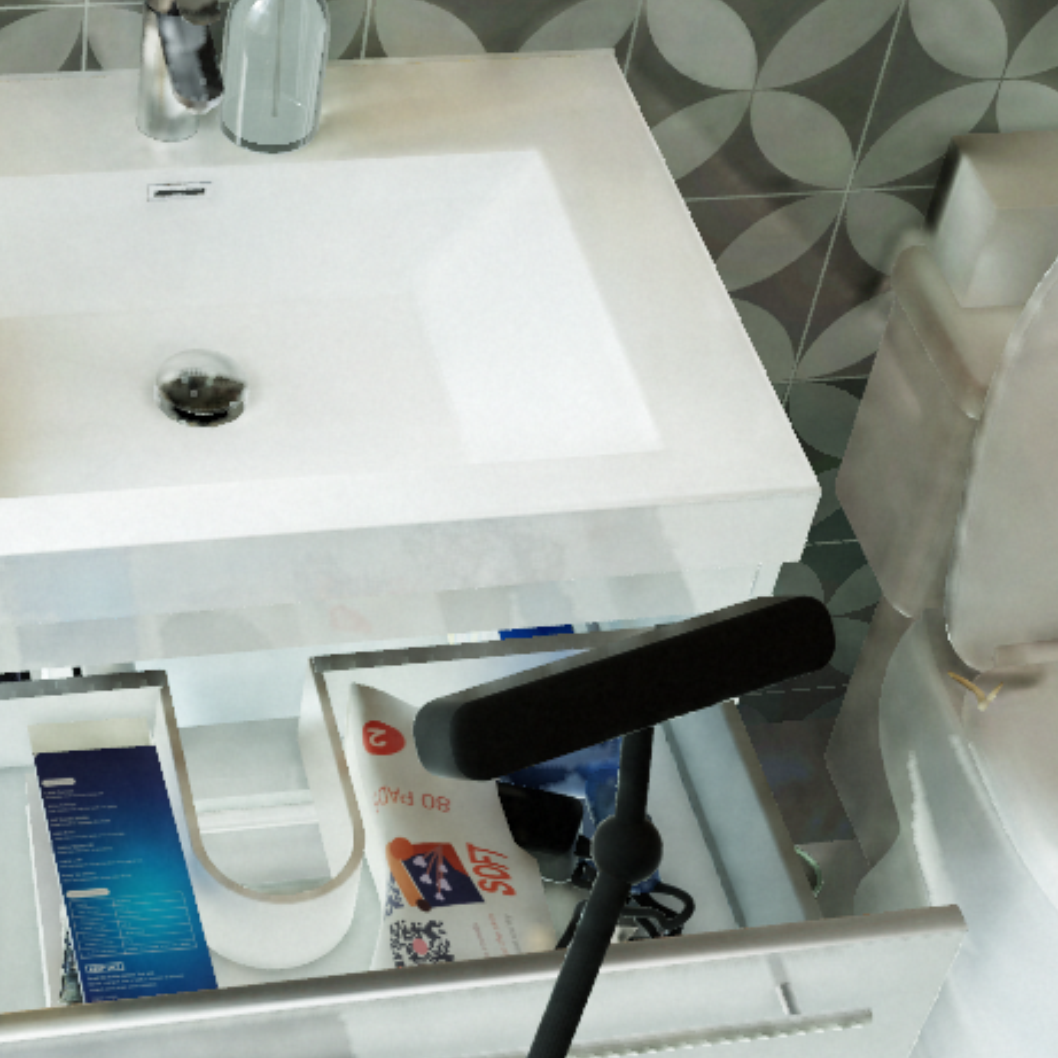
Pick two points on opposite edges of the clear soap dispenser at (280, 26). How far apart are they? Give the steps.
Real size ~ 7.6 cm
Opposite edges: (227, 20), (330, 32)
Apparent size = sqrt((330 - 227)**2 + (32 - 20)**2) = 104 px
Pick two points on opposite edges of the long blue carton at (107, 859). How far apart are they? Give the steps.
Real size ~ 8.8 cm
Opposite edges: (55, 871), (180, 844)
Apparent size = sqrt((180 - 55)**2 + (871 - 844)**2) = 128 px
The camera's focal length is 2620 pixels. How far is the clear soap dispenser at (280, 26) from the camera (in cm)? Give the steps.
Depth = focal length * real size / apparent size = 2620 * 7.6 / 104 = 191.5 cm
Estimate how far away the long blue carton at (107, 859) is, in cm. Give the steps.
Depth = focal length * real size / apparent size = 2620 * 8.8 / 128 = 180.1 cm
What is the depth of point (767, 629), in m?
1.006
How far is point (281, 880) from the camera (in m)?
1.944
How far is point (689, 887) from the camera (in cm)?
183.1
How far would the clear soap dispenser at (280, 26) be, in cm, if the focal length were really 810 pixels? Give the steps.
Depth = focal length * real size / apparent size = 810 * 7.6 / 104 = 59.2 cm
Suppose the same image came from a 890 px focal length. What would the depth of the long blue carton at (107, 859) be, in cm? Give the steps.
Depth = focal length * real size / apparent size = 890 * 8.8 / 128 = 61.2 cm
